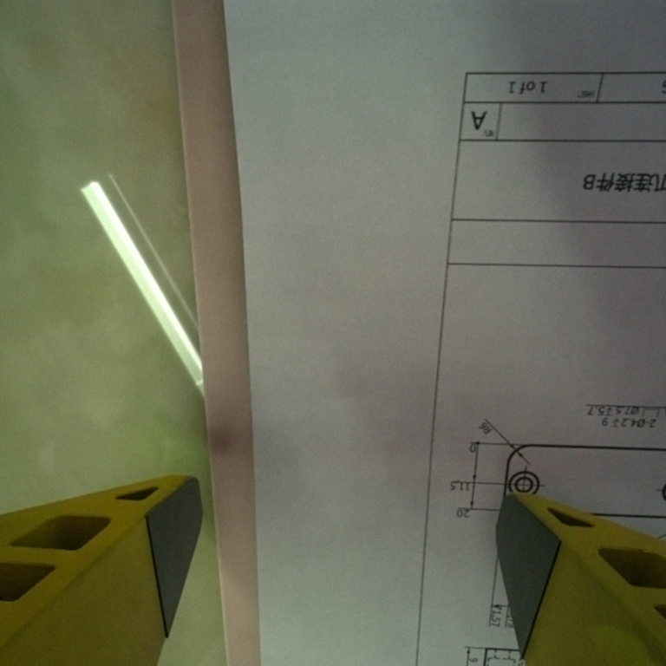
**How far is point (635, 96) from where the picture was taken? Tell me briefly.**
The z-distance from the camera to point (635, 96) is 7.7 cm.

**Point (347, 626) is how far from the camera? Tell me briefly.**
Point (347, 626) has a depth from the camera of 11.6 cm.

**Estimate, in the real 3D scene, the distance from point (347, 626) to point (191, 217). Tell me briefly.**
A straight line from point (347, 626) to point (191, 217) would be 11.1 cm long.

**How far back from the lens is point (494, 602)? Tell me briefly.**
Relative to the camera, point (494, 602) sits at a depth of 11.2 cm.

